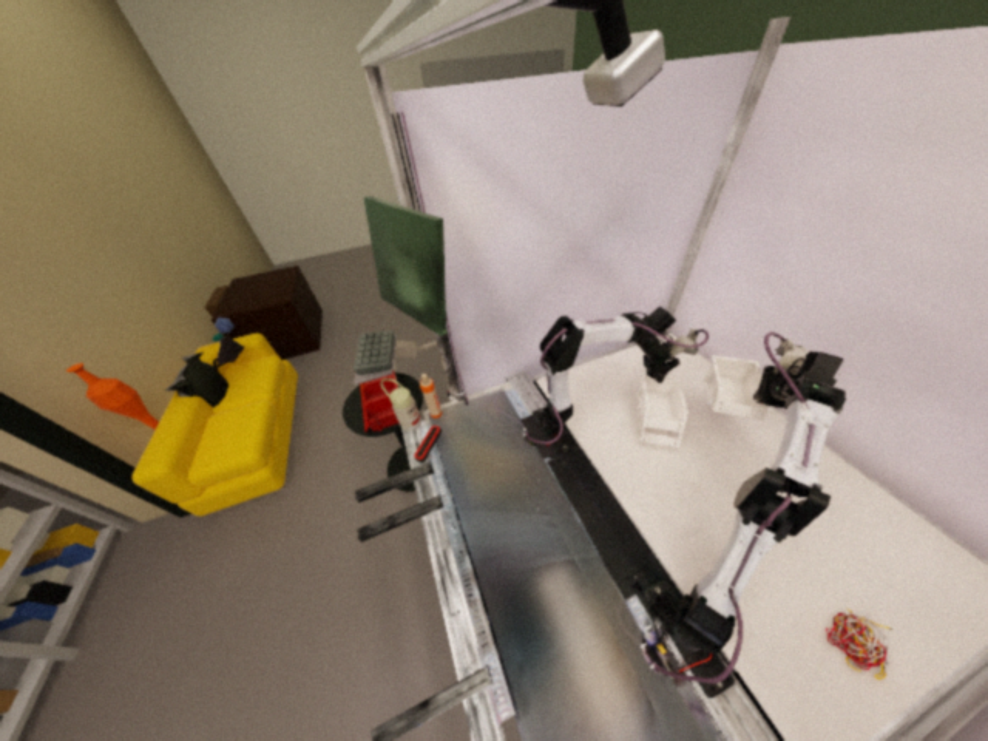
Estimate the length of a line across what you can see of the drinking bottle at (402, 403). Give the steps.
True size ≈ 21.8 cm
Edges: (390, 378), (416, 429)
Size in pixels = √((416 − 390)² + (429 − 378)²) = 57 px
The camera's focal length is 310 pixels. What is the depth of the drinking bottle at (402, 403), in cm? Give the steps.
Depth = focal length × true size ÷ size in pixels = 310 × 21.8 ÷ 57 = 118.6 cm
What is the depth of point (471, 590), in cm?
80.0
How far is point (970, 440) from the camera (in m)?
0.75
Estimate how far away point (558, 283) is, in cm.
112.5
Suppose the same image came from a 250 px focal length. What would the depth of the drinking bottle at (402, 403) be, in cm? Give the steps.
Depth = focal length × true size ÷ size in pixels = 250 × 21.8 ÷ 57 = 95.6 cm
